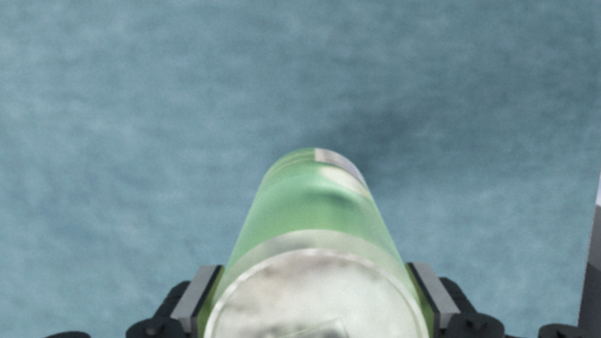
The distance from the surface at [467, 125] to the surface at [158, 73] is 0.19 m.
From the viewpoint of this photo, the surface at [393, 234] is 0.31 m away.
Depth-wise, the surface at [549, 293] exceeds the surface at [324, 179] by 0.14 m.
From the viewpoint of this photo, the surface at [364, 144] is 0.30 m away.
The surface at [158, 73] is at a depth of 0.30 m.
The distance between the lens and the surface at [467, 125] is 0.30 m.
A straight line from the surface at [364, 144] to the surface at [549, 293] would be 0.16 m long.
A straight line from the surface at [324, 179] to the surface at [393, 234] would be 0.15 m long.
